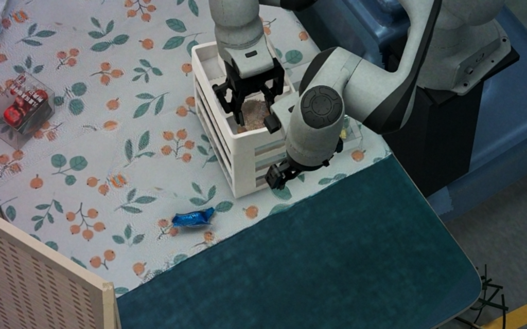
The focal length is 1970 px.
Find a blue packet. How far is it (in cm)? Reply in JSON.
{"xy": [180, 218], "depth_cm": 378.5}
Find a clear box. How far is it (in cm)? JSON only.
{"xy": [25, 108], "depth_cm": 385.1}
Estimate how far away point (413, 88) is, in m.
3.257
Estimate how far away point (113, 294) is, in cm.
269.8
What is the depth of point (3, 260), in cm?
286.8
